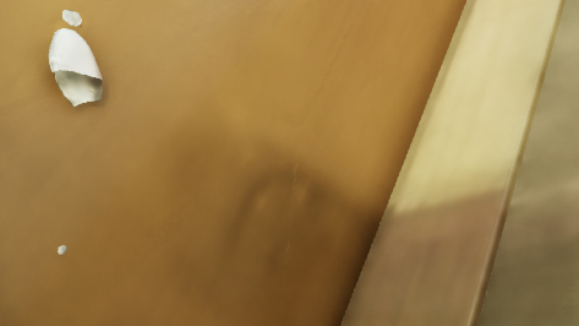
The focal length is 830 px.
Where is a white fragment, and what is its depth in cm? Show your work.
Position in the image: (77, 61)
Opposite edges: (59, 29), (88, 101)
Size in pixels = sqrt((88 - 59)^2 + (101 - 29)^2) = 78 px
Real size: about 2.0 cm
Depth = focal length * real size / size in pixels = 830 * 2.0 / 78 = 21.3 cm
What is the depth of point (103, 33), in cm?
22.4
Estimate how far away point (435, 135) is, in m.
0.256
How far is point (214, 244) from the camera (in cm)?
21.6
